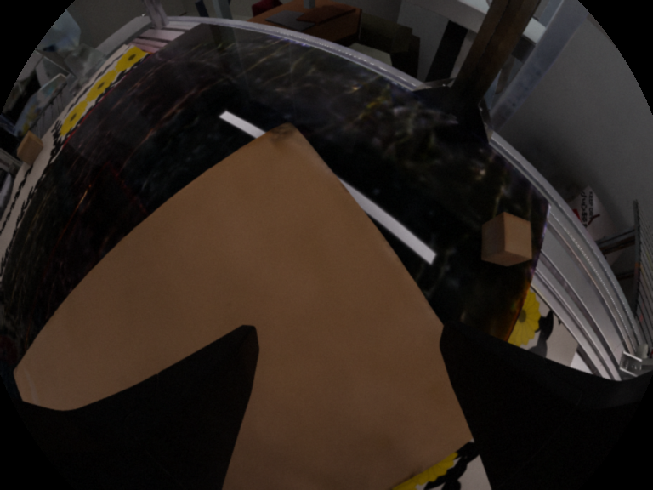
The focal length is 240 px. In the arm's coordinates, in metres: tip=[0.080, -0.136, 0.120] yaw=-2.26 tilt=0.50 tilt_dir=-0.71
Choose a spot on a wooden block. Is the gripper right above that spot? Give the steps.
Wooden block: at (508, 233)
Spot straight below the gripper: (338, 324)
Error right in the image ≈ 0.119 m
Error up in the image ≈ 0.053 m
Image right, in the arm's axes = (cos(yaw), sin(yaw)) = (cos(-2.26), sin(-2.26)) = (-0.636, -0.772)
Image up, in the arm's axes = (-sin(yaw), cos(yaw)) = (0.772, -0.636)
Move = error right × image right + error up × image up = 0.119 × (-0.636, -0.772) + 0.053 × (0.772, -0.636) = (-0.035, -0.126) m
New position = tip + move = (0.080, -0.136) + (-0.035, -0.126) = (0.045, -0.262) m
Distance to move = √((-0.035)² + (-0.126)²) = 0.131 m
Lined up (within 0.02 m)? 0.131 ≥ 0.02, so no
